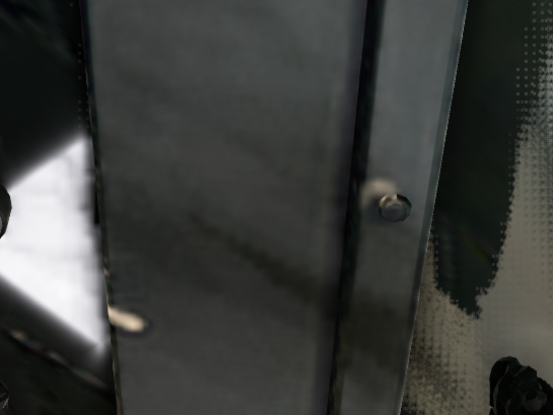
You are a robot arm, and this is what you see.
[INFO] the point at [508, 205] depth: 4.4 in
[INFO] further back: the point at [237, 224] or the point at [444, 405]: the point at [444, 405]
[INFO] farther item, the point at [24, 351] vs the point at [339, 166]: the point at [24, 351]
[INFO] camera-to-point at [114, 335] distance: 4.7 in
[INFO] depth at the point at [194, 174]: 4.1 in
